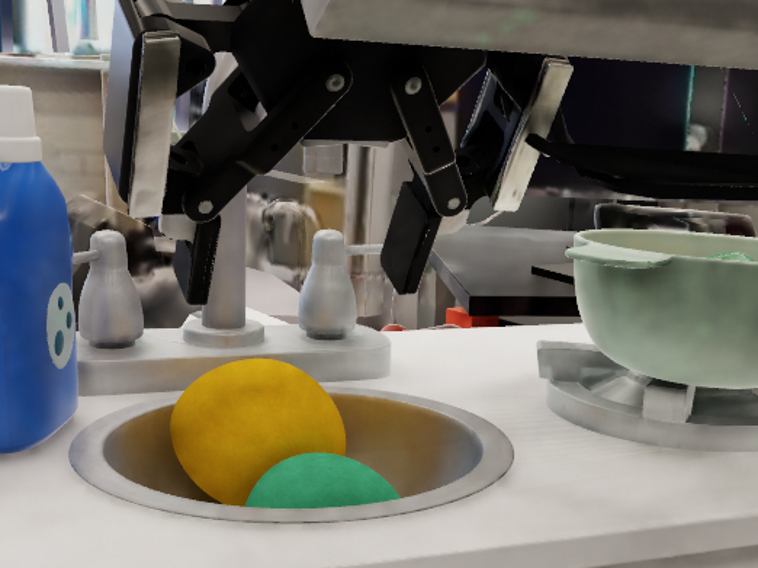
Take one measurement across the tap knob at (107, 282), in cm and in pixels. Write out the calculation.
Physical size ~ 5.1 cm
Edge pixels: (103, 231), (113, 348)
Apparent size = sqrt((113 - 103)**2 + (348 - 231)**2) = 117 px
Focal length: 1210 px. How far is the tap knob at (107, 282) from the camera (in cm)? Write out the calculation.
Depth = focal length * physical size / apparent size = 1210 * 5.1 / 117 = 52.7 cm
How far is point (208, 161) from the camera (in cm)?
36.7
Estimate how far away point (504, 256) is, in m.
1.88
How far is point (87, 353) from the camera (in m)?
0.52
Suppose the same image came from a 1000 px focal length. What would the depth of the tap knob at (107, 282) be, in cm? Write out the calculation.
Depth = focal length * physical size / apparent size = 1000 * 5.1 / 117 = 43.6 cm
